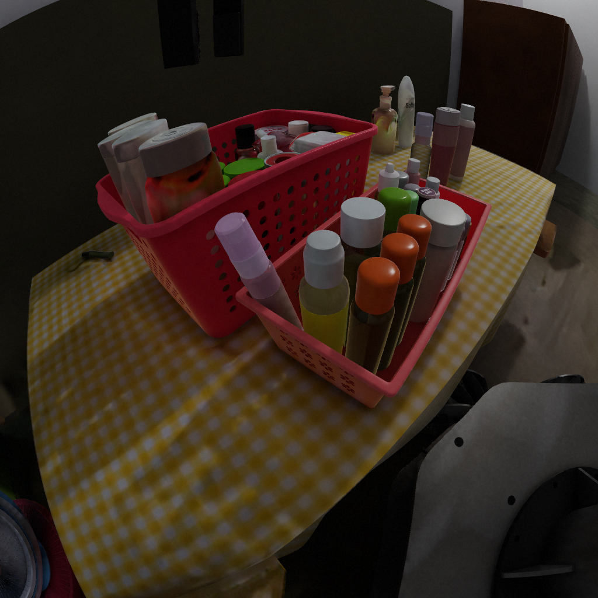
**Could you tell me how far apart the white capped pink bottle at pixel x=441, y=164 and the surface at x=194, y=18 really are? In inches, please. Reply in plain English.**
Straight-line distance, the white capped pink bottle at pixel x=441, y=164 to the surface at x=194, y=18: 16.2 inches.

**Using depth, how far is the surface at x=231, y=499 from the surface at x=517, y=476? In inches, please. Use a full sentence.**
Measured point to point, the surface at x=231, y=499 and the surface at x=517, y=476 are 13.1 inches apart.

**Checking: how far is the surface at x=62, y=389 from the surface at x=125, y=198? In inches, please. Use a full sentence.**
Measured point to point, the surface at x=62, y=389 and the surface at x=125, y=198 are 8.6 inches apart.

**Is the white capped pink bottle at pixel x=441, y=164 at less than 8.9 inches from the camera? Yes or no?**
no

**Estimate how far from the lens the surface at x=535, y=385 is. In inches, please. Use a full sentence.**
Seen from the camera, the surface at x=535, y=385 lies at a depth of 12.7 inches.

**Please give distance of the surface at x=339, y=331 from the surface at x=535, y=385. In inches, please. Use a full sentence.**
A straight line from the surface at x=339, y=331 to the surface at x=535, y=385 would be 14.0 inches long.

